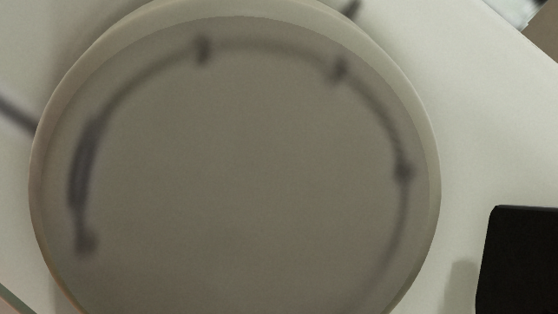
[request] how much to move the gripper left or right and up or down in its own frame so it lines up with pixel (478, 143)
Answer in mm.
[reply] right 32; up 12
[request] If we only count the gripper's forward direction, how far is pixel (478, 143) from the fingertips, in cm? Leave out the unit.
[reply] 0.6
